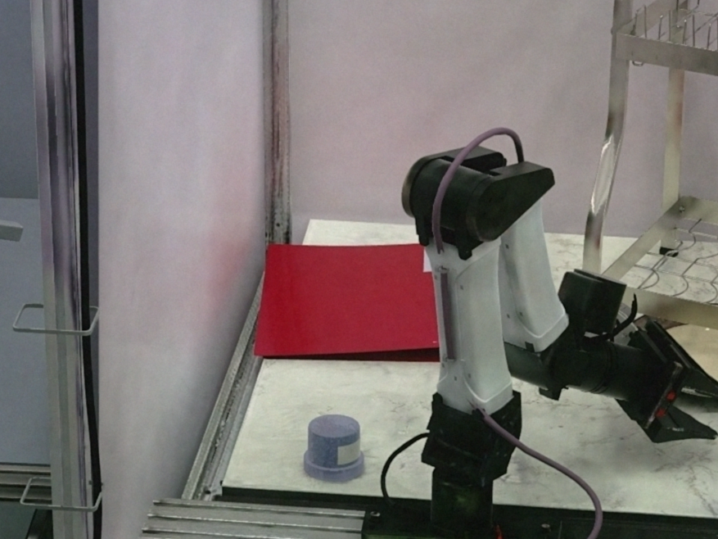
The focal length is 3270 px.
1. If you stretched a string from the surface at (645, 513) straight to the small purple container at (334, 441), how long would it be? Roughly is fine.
0.3 meters
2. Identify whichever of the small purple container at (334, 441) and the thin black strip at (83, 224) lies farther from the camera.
the small purple container
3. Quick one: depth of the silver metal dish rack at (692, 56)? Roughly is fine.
3.6 meters
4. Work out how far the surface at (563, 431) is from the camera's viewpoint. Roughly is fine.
3.6 meters
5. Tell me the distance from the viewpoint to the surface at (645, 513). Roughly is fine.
3.4 meters
